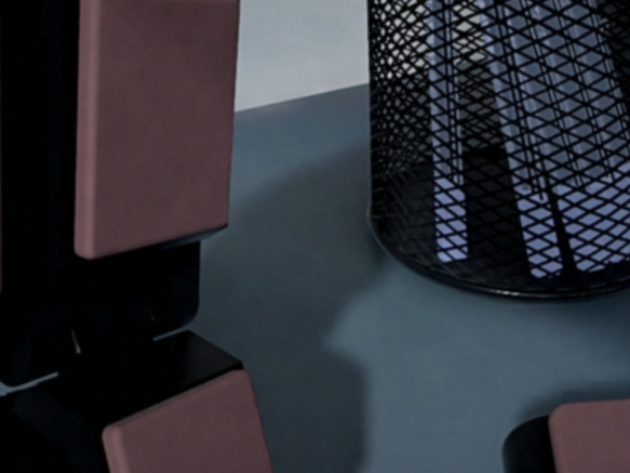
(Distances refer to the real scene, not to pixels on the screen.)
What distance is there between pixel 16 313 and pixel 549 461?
0.067 metres

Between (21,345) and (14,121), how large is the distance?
0.026m

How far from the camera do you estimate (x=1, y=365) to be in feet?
0.333

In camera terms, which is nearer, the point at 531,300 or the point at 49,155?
the point at 49,155

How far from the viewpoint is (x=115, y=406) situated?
9.9cm

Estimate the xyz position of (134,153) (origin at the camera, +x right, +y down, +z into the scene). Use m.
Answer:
(-0.020, -0.009, 0.094)

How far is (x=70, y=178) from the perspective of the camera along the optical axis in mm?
91

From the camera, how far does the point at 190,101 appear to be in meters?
0.100

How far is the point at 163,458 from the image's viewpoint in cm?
9.9

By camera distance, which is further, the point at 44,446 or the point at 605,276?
the point at 605,276

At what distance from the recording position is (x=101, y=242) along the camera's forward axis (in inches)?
3.67

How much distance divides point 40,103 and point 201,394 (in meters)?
0.040

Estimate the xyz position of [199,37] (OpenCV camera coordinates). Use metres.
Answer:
(-0.013, -0.023, 0.099)

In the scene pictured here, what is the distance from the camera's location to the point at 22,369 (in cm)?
9.9

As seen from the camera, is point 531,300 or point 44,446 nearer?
point 44,446

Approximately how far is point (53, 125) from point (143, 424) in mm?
35

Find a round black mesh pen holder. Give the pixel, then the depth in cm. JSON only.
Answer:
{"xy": [496, 222], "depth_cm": 20.4}

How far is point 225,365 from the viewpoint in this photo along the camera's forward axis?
11.4cm
